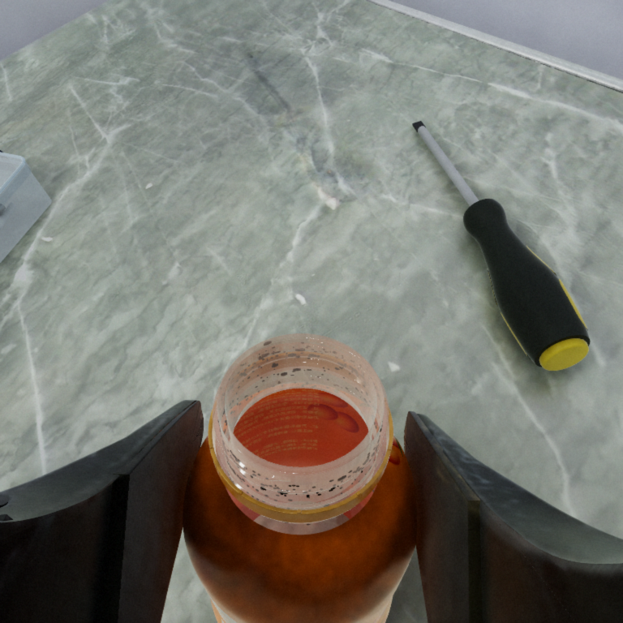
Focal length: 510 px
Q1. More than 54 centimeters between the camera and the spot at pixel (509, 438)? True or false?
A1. False.

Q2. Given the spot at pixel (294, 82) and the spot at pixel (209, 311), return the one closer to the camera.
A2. The spot at pixel (209, 311), it seems.

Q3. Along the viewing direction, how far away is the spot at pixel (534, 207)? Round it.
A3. Roughly 31 centimeters from the viewpoint.

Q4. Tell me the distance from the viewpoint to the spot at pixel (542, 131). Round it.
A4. It's about 34 centimeters away.

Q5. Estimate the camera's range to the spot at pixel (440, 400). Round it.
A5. 25 centimeters or so.

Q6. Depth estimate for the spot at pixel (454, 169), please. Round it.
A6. It's 32 centimeters away.

